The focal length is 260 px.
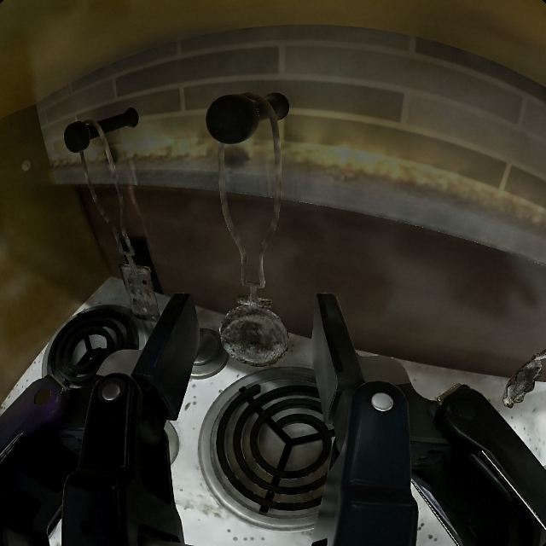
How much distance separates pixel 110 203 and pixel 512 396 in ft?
1.256

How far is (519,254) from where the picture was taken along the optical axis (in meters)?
0.101

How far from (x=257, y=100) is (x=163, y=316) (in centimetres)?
7.7

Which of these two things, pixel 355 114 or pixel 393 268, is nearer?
pixel 355 114

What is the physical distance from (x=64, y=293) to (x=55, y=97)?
0.687 ft

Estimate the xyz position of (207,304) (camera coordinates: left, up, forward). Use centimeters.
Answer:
(6.7, -3.2, 26.5)

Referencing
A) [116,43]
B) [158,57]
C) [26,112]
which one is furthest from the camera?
[26,112]

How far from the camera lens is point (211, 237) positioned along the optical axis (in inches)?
8.07

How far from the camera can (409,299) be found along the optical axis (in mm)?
176

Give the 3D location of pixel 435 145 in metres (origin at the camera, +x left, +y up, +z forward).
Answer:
(-0.072, 0.056, 0.092)

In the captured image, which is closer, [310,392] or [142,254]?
[310,392]

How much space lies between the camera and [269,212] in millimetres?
173

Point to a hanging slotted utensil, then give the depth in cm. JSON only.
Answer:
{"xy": [138, 270], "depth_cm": 17.0}

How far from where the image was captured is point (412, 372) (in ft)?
0.684

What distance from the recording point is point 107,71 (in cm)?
11.1

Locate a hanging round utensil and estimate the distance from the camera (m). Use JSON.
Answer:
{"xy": [247, 344], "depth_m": 0.168}

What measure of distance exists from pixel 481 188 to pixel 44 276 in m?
0.364

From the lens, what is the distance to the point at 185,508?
0.408 ft

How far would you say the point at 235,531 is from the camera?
11.5 centimetres
